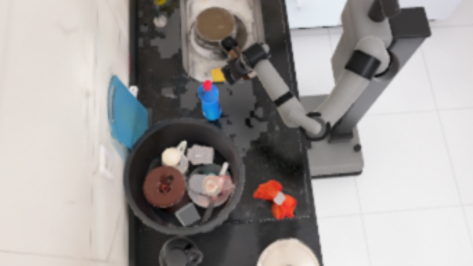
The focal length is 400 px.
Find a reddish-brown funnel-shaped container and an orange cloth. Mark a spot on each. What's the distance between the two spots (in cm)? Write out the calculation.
Reddish-brown funnel-shaped container: at (166, 193), depth ≈ 126.2 cm
Orange cloth: at (280, 202), depth ≈ 138.4 cm
Difference in the image plane ≈ 36.8 cm
Depth difference = 138.4 - 126.2 = 12.2 cm
Total distance = sqrt(difference in the image plane^2 + depth difference^2) = sqrt(36.8^2 + 12.2^2) = 38.8 cm
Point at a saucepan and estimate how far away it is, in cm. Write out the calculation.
Position in the image: (215, 24)
Opposite edges: (195, 27), (235, 27)
Apparent size = 235 - 195 = 40 px
Real size ≈ 17.2 cm
Distance from the camera = focal length * real size / apparent size = 400 * 17.2 / 40 = 172.0 cm
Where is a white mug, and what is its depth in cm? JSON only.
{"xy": [173, 154], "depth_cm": 136.3}
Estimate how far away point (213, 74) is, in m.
1.746
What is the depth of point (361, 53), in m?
1.126
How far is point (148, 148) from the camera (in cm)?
137.8
